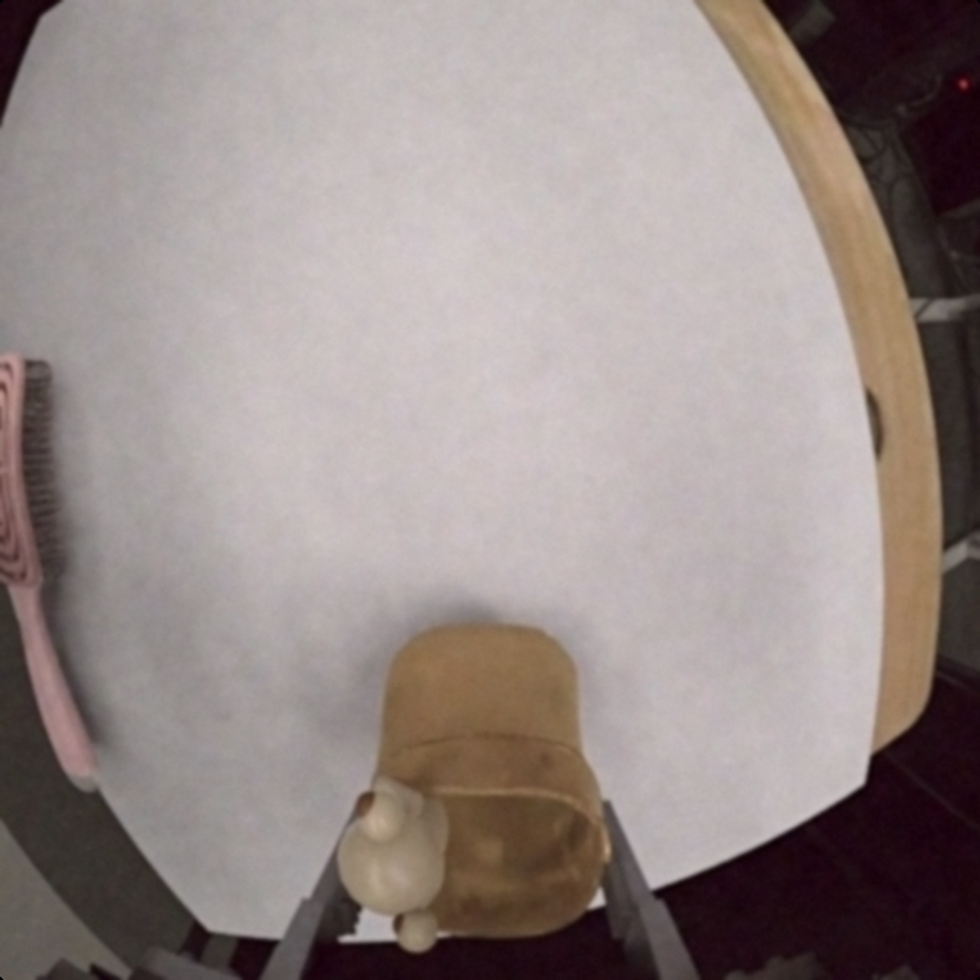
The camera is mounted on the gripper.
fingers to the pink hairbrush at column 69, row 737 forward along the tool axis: 3.6cm.
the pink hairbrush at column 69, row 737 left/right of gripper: Left.
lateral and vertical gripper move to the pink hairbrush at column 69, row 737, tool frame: Left by 21.5cm; down by 3.2cm.
